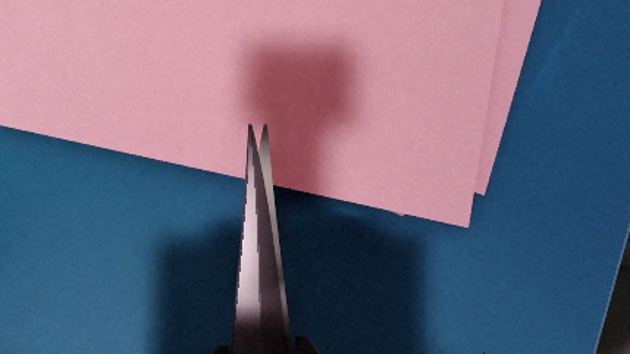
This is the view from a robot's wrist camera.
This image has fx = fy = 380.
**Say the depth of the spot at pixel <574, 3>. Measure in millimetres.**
~190 mm.

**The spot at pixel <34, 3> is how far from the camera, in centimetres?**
~14.2 cm.

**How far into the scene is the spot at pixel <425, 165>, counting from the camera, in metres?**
~0.158 m.

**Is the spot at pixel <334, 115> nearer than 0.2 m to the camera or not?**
Yes.

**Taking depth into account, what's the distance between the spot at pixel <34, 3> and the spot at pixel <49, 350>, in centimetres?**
~13.5 cm.

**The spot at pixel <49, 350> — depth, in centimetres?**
~12.6 cm.

